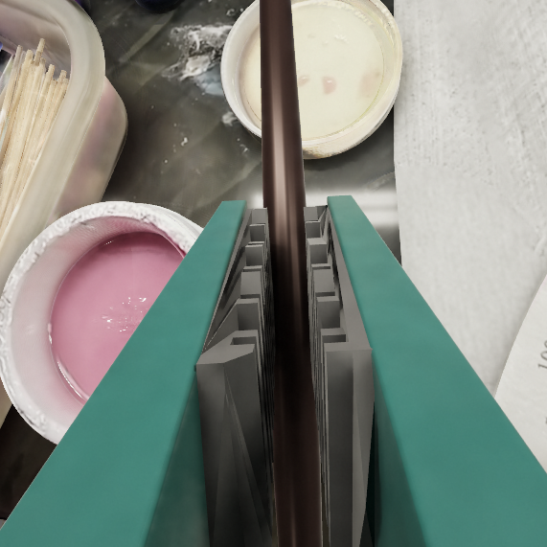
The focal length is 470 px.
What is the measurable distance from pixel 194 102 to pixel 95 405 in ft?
0.543

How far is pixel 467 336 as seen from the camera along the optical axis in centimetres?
14.4

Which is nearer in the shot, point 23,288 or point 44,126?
point 23,288

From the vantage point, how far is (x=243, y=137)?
0.563ft

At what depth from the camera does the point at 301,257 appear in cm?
8.2

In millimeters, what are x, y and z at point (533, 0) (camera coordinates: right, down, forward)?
(90, -95, 152)

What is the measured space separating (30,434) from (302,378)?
0.139 metres

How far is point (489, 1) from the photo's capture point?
0.153m

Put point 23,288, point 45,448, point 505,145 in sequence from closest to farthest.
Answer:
point 23,288 → point 505,145 → point 45,448

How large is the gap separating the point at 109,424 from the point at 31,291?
111mm

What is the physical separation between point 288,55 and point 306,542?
8.6cm

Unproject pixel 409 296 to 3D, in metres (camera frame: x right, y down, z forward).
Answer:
(0.013, 0.002, 0.042)

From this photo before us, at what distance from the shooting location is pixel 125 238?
0.442 ft

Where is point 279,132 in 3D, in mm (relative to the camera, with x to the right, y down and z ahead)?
(1, -26, 85)

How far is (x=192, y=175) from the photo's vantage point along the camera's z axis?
0.572ft

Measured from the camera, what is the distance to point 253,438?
4.0cm

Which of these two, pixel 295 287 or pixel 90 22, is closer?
pixel 295 287

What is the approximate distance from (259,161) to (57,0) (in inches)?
3.12

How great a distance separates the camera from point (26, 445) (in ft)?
0.574

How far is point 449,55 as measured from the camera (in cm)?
15.4

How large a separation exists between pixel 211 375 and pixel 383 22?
0.158 meters

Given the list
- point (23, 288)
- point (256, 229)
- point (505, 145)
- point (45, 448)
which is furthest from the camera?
point (45, 448)
